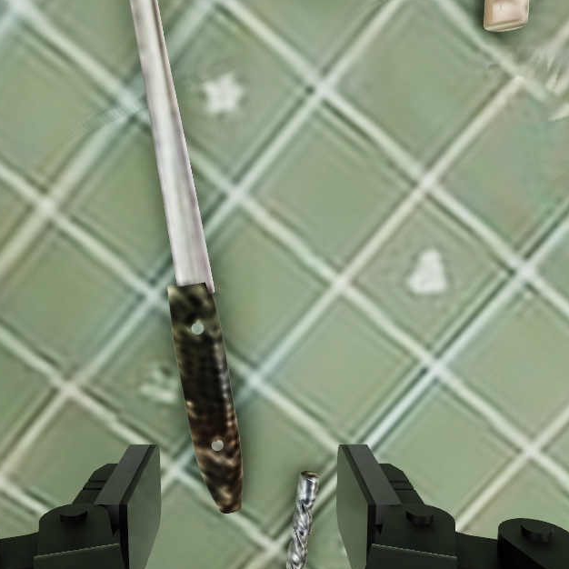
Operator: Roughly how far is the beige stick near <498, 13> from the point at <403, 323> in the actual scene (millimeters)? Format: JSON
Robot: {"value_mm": 108}
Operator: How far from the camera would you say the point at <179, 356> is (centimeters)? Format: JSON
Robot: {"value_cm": 21.1}
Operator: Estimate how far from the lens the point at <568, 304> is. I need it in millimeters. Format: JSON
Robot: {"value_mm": 234}
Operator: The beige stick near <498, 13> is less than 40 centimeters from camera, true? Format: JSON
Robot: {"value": true}
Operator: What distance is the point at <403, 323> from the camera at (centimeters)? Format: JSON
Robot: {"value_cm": 23.1}
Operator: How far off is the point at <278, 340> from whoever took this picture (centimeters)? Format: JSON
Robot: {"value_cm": 22.8}
